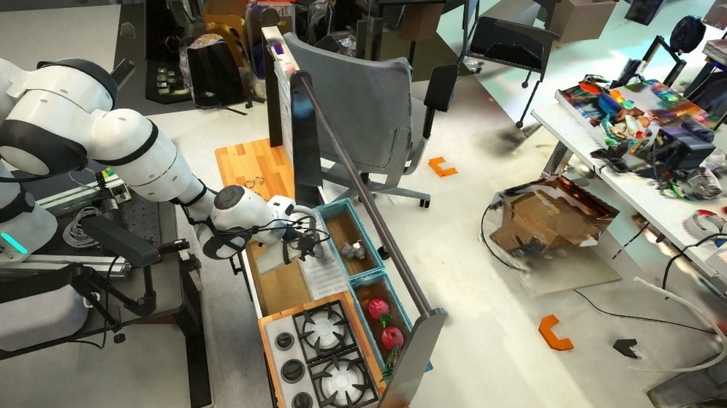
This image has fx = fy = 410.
What distance is there between the toy radish @ column 380, row 313 and the teal planter box @ column 347, row 226 (centimeters)? A rough figure will do. Number only. -> 30
Order the toy radish @ column 380, row 313 and the teal planter box @ column 347, row 226 by distance to the camera: which is closest? -> toy radish
Please tell me the depth of the coiled grey cable @ column 73, row 241 as seen from the camera. (Unit: centimeters) A rough figure will do. Number only. -> 105
So how far away from us is the surface at column 32, row 155 in this picture (centimeters)? A rough figure will do. Number only. -> 62
